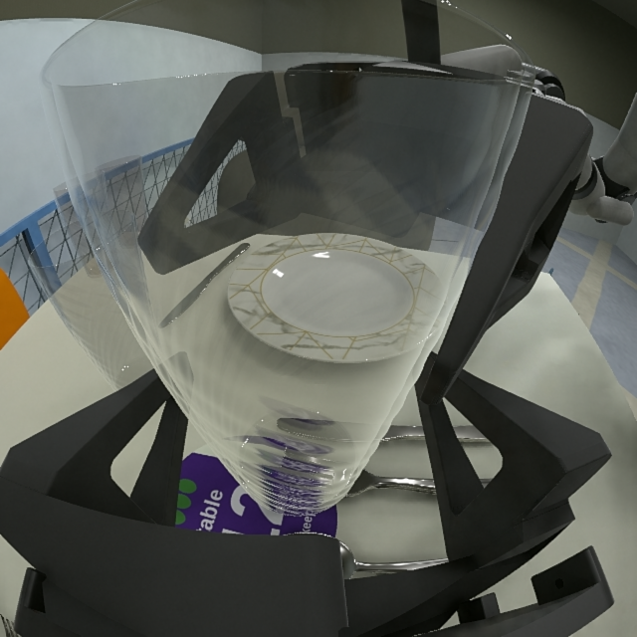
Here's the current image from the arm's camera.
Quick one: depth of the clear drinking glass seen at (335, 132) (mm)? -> roughly 20 millimeters
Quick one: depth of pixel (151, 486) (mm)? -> roughly 84 millimeters
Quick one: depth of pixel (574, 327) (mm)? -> roughly 338 millimeters
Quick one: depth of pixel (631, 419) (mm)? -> roughly 217 millimeters
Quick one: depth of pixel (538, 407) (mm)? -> roughly 64 millimeters
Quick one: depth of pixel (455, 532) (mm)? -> roughly 79 millimeters
